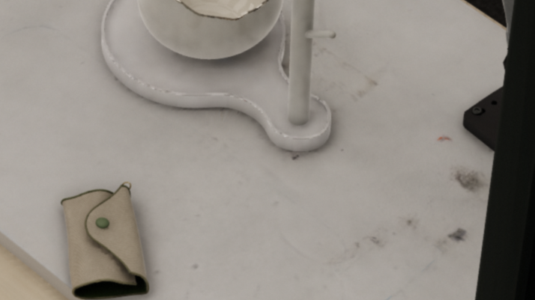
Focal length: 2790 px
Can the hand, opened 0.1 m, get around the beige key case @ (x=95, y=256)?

Yes.

